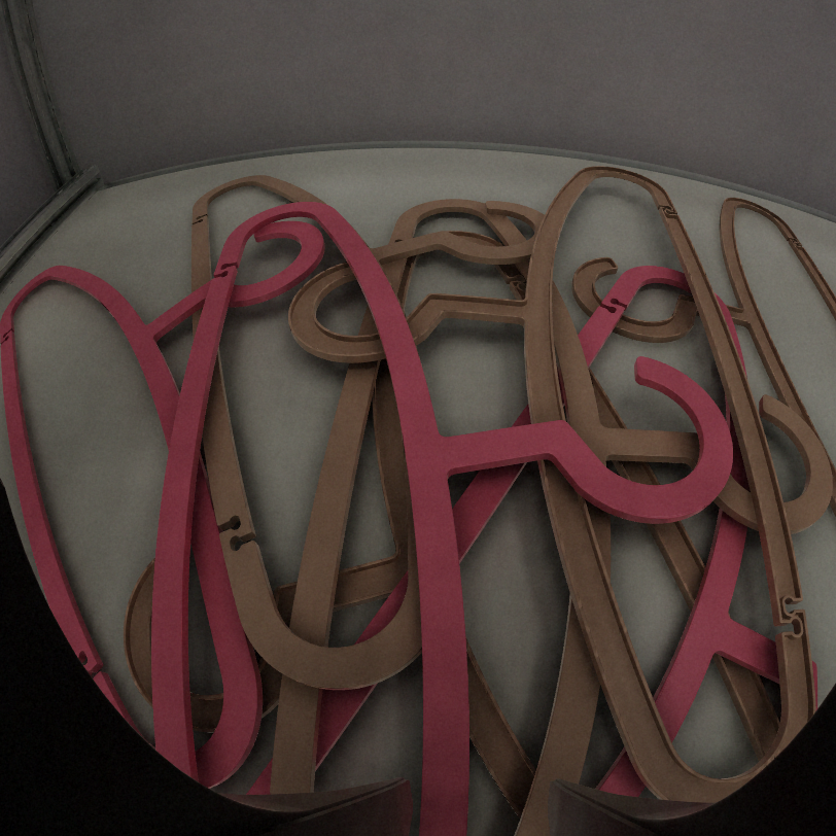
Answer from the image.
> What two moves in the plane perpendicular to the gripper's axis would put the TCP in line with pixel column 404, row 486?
Left: 1.3 inches / up: 2.1 inches
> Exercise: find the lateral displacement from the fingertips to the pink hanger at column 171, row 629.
Left: 4.1 inches
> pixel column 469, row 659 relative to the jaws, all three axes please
Left: 0.2 inches / up: 0.1 inches / forward: 2.4 inches
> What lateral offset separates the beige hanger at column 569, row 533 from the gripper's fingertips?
Right: 1.2 inches
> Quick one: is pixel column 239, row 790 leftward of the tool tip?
Yes
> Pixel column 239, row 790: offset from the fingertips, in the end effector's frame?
Left: 3.3 inches / down: 1.4 inches / forward: 0.8 inches
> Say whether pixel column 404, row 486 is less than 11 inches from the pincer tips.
Yes
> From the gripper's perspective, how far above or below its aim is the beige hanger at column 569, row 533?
Up: 1.7 inches
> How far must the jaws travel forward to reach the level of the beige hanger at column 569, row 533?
3.0 inches
